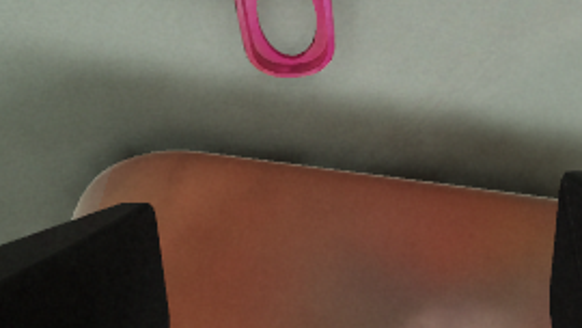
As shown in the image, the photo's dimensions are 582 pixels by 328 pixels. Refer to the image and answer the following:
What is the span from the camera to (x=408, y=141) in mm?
244

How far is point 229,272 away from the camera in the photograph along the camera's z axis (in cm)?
21.1

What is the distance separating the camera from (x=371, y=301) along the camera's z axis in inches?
8.38

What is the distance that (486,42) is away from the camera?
0.215 m

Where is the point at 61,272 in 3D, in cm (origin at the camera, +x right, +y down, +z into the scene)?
(-1.4, 0.7, 5.4)

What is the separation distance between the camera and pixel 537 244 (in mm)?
239

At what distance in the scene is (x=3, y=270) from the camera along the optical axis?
0.162 ft

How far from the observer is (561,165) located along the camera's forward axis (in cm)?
25.2

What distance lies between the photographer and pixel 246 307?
0.205 meters

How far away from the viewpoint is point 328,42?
8.19 inches
